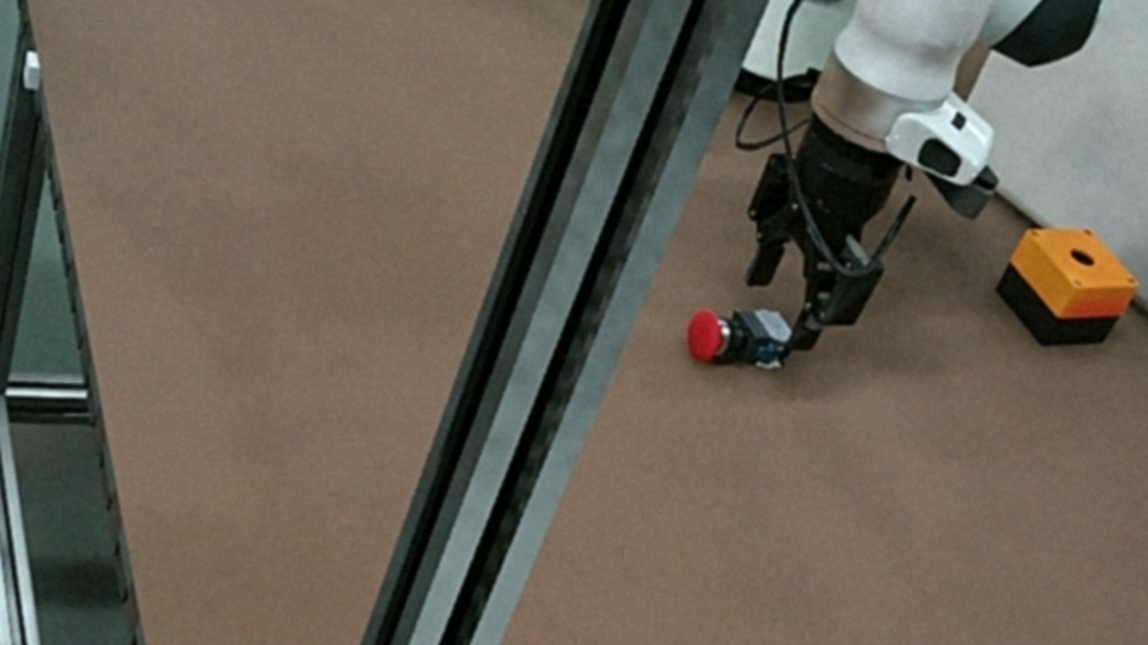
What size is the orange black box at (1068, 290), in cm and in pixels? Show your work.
Actual size ~ 11.1 cm
Endpoints: (1022, 238), (1108, 335)
Apparent size = sqrt((1108 - 1022)**2 + (335 - 238)**2) = 130 px
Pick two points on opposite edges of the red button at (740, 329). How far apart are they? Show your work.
Actual size ~ 3.8 cm
Endpoints: (739, 360), (741, 310)
Apparent size = sqrt((741 - 739)**2 + (360 - 310)**2) = 50 px
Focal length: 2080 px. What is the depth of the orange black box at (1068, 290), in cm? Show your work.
Depth = focal length * actual size / apparent size = 2080 * 11.1 / 130 = 177.6 cm
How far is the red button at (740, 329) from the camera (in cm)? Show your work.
Depth = focal length * actual size / apparent size = 2080 * 3.8 / 50 = 158.1 cm
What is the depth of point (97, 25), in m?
1.696
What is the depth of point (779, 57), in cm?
153.2
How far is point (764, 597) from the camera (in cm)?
140.8
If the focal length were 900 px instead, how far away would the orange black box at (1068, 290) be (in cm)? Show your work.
Depth = focal length * actual size / apparent size = 900 * 11.1 / 130 = 76.8 cm
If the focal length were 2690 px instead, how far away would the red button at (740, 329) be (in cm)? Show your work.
Depth = focal length * actual size / apparent size = 2690 * 3.8 / 50 = 204.4 cm
